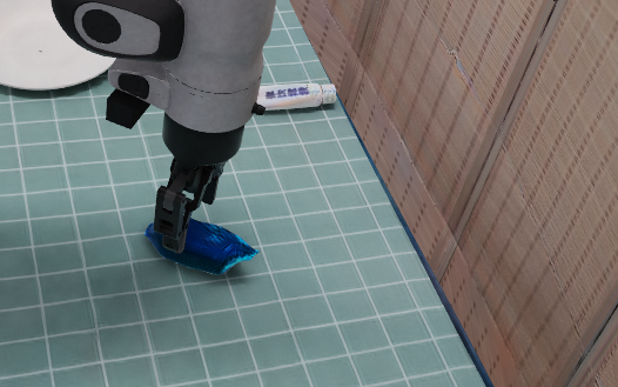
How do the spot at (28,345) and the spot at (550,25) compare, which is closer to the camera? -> The spot at (28,345)
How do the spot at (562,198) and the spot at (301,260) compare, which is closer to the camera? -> The spot at (301,260)
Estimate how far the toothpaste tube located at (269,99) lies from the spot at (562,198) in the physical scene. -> ~39.6 cm
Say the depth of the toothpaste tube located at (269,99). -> ~118.2 cm
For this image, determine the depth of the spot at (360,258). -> ~104.0 cm
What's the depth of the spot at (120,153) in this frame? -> ~109.7 cm
